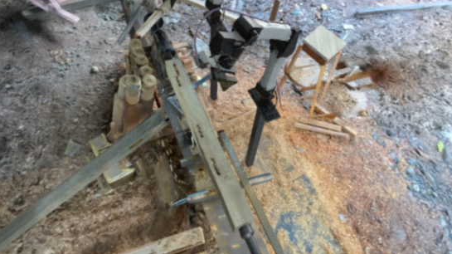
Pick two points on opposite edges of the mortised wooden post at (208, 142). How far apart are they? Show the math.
Physical span ≈ 9.1 cm
Edges: (197, 148), (218, 139)
Span in pixels = √((218 - 197)² + (148 - 139)²) = 23 px
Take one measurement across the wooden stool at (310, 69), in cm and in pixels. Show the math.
Physical span ≈ 34.3 cm
Edges: (289, 60), (330, 78)
Span in pixels = √((330 - 289)² + (78 - 60)²) = 45 px
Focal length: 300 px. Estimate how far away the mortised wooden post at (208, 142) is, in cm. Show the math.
Depth = focal length × physical span / span in pixels = 300 × 9.1 / 23 = 118.7 cm
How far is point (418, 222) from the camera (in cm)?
206.3
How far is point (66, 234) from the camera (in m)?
1.741
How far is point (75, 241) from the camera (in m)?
1.722
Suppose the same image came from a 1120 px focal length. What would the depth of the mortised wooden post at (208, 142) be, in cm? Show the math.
Depth = focal length × physical span / span in pixels = 1120 × 9.1 / 23 = 443.1 cm
